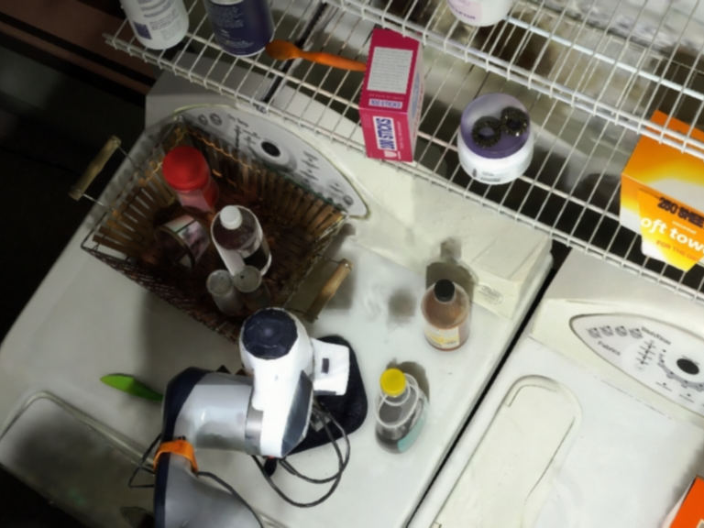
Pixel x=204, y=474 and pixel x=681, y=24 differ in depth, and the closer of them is pixel x=204, y=474.
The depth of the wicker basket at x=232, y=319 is 215 cm.
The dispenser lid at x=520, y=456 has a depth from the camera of 203 cm.
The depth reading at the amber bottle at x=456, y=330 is 202 cm.
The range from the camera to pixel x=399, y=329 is 213 cm.
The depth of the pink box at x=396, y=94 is 176 cm.
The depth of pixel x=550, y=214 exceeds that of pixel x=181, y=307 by 57 cm.
